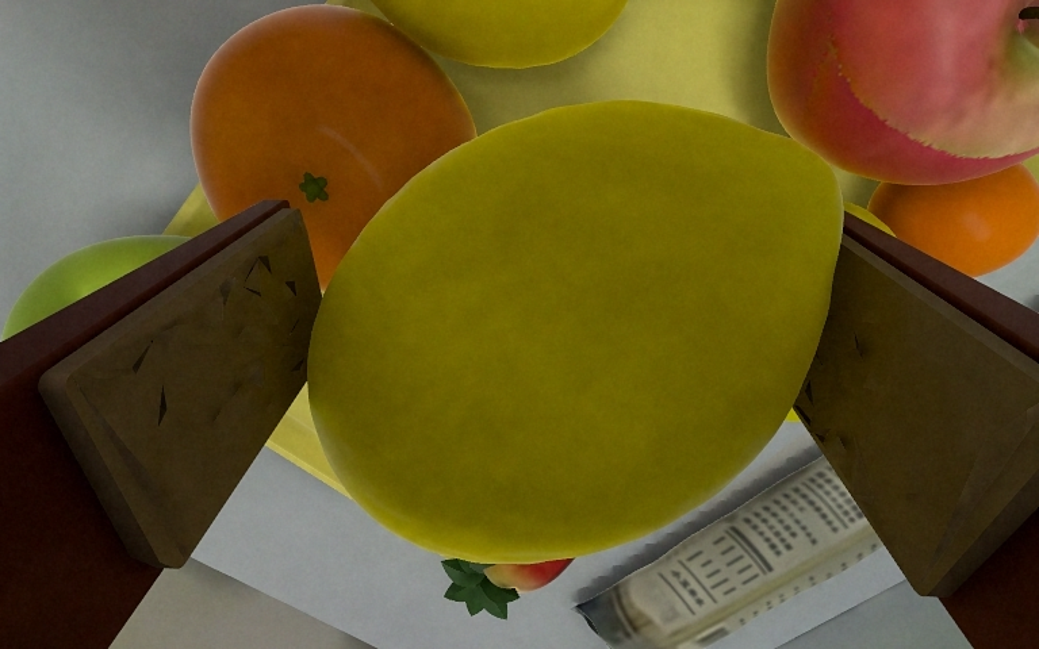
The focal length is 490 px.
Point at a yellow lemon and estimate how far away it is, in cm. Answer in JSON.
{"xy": [632, 275], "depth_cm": 4.2}
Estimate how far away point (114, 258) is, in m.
0.141
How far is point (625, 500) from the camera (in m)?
0.048
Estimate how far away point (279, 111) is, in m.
0.108
